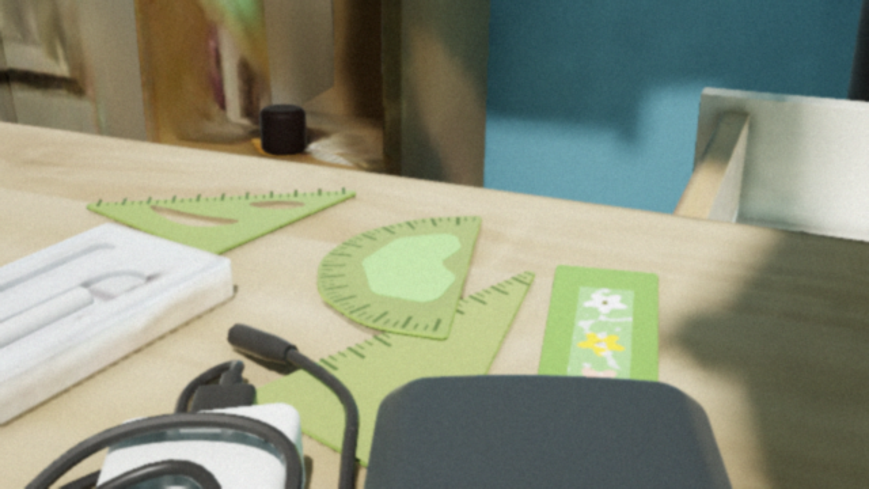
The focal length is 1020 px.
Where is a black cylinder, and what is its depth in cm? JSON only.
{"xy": [279, 121], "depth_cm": 155.4}
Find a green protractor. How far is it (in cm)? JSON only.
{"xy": [403, 294], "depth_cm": 32.0}
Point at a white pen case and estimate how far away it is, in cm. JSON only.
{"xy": [107, 311], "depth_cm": 29.2}
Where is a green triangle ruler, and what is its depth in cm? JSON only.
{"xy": [132, 213], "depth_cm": 38.8}
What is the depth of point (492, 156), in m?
1.798
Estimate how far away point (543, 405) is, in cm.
23.9
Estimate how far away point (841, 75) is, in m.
1.530
